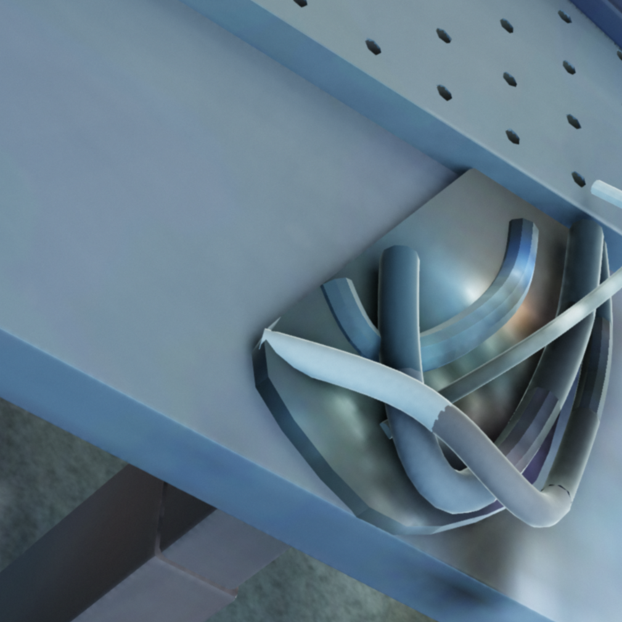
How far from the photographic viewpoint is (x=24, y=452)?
1470 millimetres

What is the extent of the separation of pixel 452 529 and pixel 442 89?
14.3 centimetres

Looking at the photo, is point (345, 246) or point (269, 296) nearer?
point (269, 296)

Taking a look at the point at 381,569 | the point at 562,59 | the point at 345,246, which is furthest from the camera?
the point at 562,59

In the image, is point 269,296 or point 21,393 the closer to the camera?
point 21,393

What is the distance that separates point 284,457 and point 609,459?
118mm

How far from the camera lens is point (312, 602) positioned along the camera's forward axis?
1.584 metres

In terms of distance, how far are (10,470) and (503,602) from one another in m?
1.034

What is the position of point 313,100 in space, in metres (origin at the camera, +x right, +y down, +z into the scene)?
(0.001, -0.056, 0.517)

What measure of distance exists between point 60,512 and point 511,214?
3.178 feet

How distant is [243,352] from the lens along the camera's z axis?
0.441 meters

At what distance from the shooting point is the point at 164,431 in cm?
41.7

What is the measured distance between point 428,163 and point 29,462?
976mm

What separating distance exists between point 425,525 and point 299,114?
12.5 cm

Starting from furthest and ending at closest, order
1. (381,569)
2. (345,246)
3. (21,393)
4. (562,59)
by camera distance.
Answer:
(562,59), (345,246), (381,569), (21,393)

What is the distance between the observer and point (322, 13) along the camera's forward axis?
0.520 metres

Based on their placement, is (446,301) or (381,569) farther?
(446,301)

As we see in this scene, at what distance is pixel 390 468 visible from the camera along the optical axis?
444mm

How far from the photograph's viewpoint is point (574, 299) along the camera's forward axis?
0.515m

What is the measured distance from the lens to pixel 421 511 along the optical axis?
443 mm

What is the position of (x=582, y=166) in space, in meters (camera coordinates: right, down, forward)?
(0.079, -0.042, 0.565)

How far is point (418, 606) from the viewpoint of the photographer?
45.7 cm

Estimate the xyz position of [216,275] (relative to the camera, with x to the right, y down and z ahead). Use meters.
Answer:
(-0.022, -0.008, 0.450)
